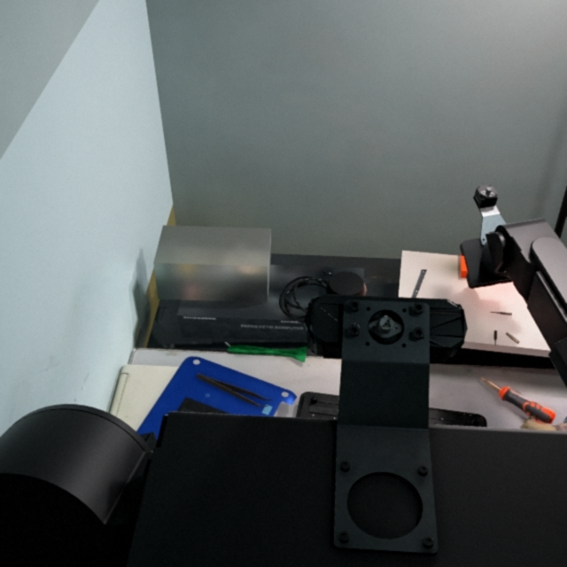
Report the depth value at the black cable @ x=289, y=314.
It's roughly 1.178 m from the lens.

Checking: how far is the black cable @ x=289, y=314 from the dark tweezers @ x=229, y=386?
Approximately 0.153 m.

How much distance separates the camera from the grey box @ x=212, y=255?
It's about 1.168 m away.

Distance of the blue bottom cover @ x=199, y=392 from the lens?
The blue bottom cover @ x=199, y=392 sits about 1.092 m away.

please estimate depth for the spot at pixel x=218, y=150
Approximately 1.386 m.

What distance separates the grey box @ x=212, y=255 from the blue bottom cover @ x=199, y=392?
Looks like 0.212 m.

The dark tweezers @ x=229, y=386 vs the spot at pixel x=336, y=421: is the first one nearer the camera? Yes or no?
No

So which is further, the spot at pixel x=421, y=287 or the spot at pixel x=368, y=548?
That would be the spot at pixel x=421, y=287.

